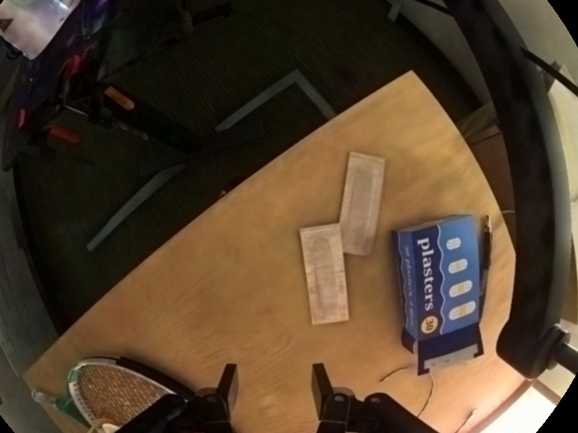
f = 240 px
| hand lateral shift for the wrapped plaster at pixel (353, 203) | Right: 71 millimeters. |
| fingertip-to-plaster at pixel (320, 259) lateral offset | Right: 40 millimeters. |
| forward gap from the jaw tips along the gripper's pointing direction to the surface at (313, 159) | 60 millimeters. |
| the wrapped plaster at pixel (353, 203) camera depth | 204 millimeters. |
| distance, fingertips to the tennis racket at pixel (136, 366) | 208 millimeters. |
| offset to the pen at pixel (484, 266), gripper frame | Right: 230 millimeters; up: 55 millimeters; forward: 42 millimeters. |
